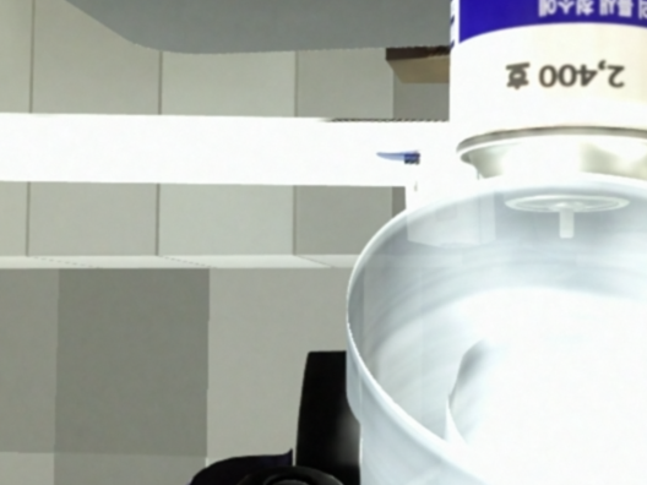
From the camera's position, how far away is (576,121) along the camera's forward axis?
28.0 cm

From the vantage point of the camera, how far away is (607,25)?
0.917ft

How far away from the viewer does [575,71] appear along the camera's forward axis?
27.9cm

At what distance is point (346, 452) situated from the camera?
0.425 feet

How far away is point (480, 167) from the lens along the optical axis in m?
0.304

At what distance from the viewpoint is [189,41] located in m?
0.867

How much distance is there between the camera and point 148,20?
0.814 m

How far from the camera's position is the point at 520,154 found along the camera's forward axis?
289 mm

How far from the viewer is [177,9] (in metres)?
0.786
